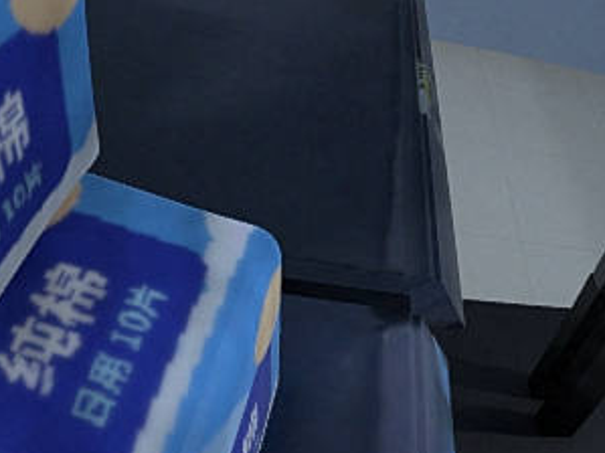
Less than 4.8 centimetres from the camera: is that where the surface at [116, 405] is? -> no
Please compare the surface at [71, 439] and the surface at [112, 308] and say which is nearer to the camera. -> the surface at [71, 439]
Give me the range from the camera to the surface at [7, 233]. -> around 12.3 centimetres
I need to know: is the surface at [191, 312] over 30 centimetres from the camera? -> no
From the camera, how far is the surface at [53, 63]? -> around 12.8 centimetres
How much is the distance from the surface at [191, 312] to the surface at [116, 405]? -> around 2.9 centimetres
